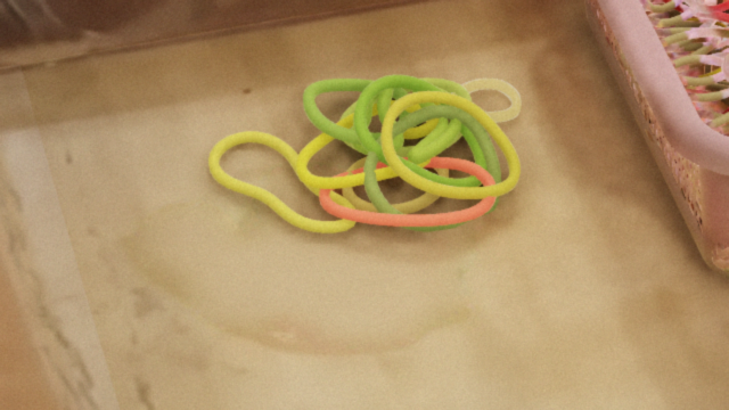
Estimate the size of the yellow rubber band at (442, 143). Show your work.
True size ~ 3.6 cm
Opposite edges: (381, 128), (520, 163)
Apparent size = sqrt((520 - 381)**2 + (163 - 128)**2) = 143 px
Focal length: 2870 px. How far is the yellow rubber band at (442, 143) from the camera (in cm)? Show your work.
Depth = focal length * true size / apparent size = 2870 * 3.6 / 143 = 72.3 cm
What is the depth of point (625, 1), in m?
0.69
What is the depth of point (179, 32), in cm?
76.5
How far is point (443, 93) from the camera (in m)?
0.72
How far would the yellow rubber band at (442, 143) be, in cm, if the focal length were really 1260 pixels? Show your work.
Depth = focal length * true size / apparent size = 1260 * 3.6 / 143 = 31.7 cm
